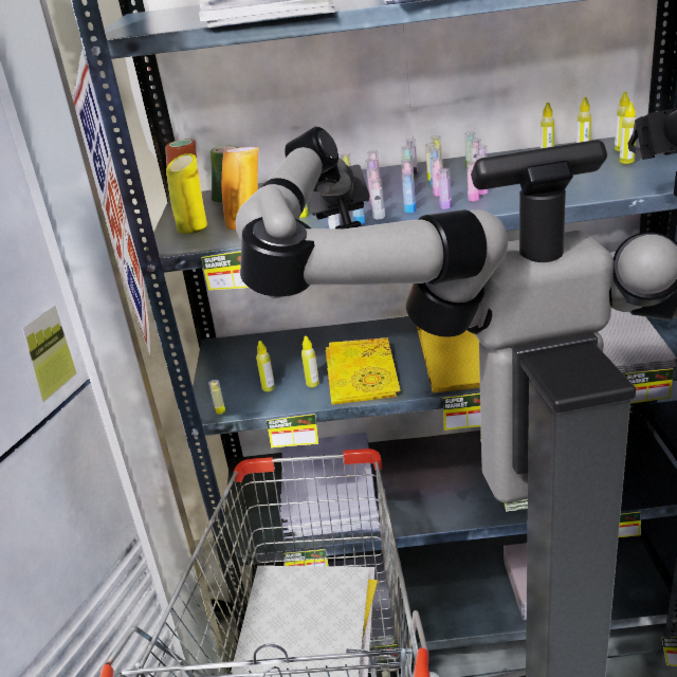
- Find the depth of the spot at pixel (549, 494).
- about 1.07m
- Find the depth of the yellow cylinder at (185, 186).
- about 1.49m
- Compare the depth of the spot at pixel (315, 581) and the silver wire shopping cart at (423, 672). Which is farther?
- the spot at pixel (315, 581)
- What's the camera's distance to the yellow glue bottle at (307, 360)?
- about 1.69m
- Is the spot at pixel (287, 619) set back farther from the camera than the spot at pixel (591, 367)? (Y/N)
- Y
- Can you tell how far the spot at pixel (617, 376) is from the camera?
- about 1.01m
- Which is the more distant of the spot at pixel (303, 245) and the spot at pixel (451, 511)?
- the spot at pixel (451, 511)
